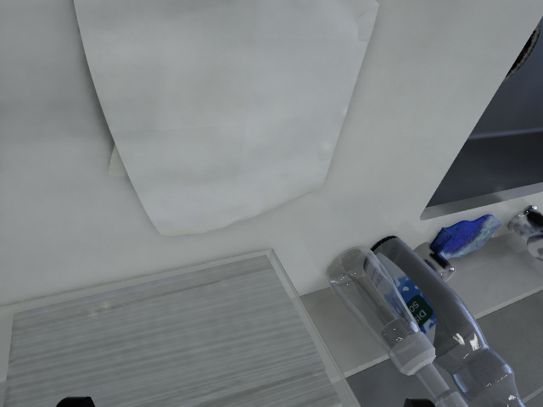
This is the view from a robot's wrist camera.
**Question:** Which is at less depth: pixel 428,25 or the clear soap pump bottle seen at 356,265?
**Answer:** Checking pixel 428,25 against the clear soap pump bottle seen at 356,265, the one with less depth is pixel 428,25.

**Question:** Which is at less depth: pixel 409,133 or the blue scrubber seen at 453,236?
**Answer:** Checking pixel 409,133 against the blue scrubber seen at 453,236, the one with less depth is pixel 409,133.

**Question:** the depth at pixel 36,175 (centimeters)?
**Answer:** The depth of pixel 36,175 is 20.0 cm.

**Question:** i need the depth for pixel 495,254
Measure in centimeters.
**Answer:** Relative to the camera, pixel 495,254 sits at a depth of 57.5 cm.

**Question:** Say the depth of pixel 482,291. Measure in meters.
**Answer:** The z-distance from the camera to pixel 482,291 is 0.507 m.

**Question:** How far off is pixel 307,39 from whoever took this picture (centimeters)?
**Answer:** From the viewpoint of this photo, pixel 307,39 is 20.5 cm away.

